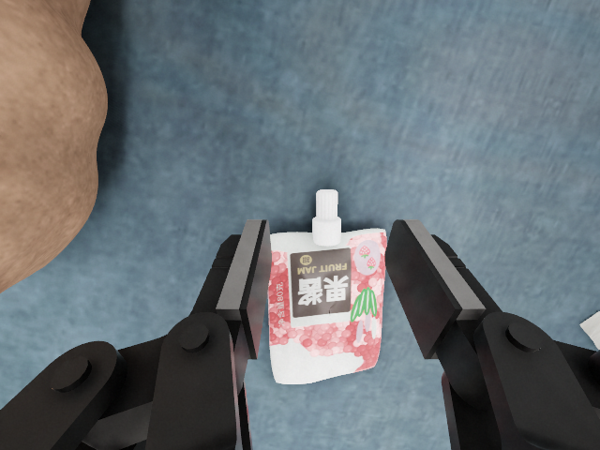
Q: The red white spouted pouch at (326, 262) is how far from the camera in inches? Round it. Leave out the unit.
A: 6
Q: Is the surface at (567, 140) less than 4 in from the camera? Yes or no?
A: No
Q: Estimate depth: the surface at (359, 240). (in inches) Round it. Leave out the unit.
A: 6
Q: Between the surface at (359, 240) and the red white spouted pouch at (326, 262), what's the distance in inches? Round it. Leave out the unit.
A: 1
